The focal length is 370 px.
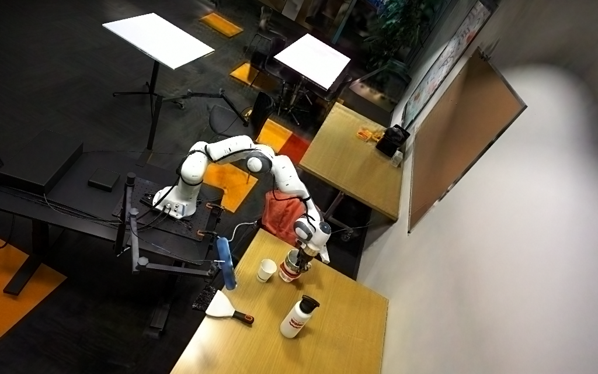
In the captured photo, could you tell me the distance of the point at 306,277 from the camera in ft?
6.993

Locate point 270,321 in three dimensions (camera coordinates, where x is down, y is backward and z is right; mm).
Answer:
(668, -1831, -143)

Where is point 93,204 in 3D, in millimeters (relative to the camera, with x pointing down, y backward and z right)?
(89, -1837, -1022)

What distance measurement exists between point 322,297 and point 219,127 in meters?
1.898

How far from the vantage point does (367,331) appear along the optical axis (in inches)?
79.81

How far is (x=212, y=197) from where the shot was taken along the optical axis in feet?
7.255

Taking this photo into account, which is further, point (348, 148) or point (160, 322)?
point (348, 148)

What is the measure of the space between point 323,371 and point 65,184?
1569 millimetres

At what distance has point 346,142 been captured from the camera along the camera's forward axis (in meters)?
3.562

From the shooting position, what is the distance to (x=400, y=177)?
11.523ft

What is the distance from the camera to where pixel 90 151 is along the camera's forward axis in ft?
6.820

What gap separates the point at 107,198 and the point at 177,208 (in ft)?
1.171

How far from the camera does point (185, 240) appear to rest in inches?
75.22

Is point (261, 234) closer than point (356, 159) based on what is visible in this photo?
Yes

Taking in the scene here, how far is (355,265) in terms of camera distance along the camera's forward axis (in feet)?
11.260

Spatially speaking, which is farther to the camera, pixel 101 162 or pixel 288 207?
pixel 288 207

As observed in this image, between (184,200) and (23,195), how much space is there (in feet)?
2.358
